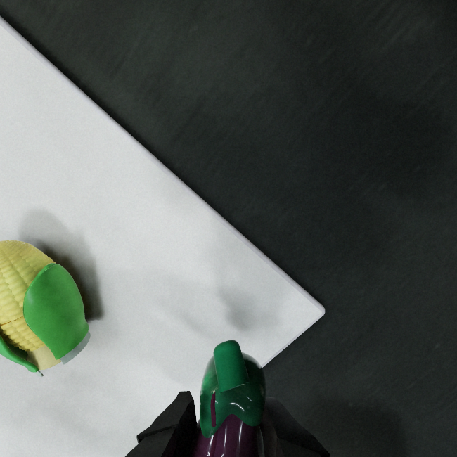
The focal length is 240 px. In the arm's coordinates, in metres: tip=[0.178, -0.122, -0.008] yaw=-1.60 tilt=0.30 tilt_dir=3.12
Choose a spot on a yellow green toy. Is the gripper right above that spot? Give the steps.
Yellow green toy: pixel (55, 311)
Where the gripper would land: (231, 332)
Error right in the image ≈ -0.098 m
Error up in the image ≈ 0.040 m
Image right, in the arm's axes = (cos(yaw), sin(yaw)) = (cos(-1.60), sin(-1.60)) = (-0.029, -1.000)
Image up, in the arm's axes = (-sin(yaw), cos(yaw)) = (1.000, -0.029)
Move = error right × image right + error up × image up = -0.098 × (-0.029, -1.000) + 0.040 × (1.000, -0.029) = (0.043, 0.097) m
Goal = tip + move = (0.178, -0.122) + (0.043, 0.097) = (0.221, -0.025) m
Length of the move = √(0.043² + 0.097²) = 0.106 m
Lined up (within 0.02 m)? 0.106 ≥ 0.02, so no
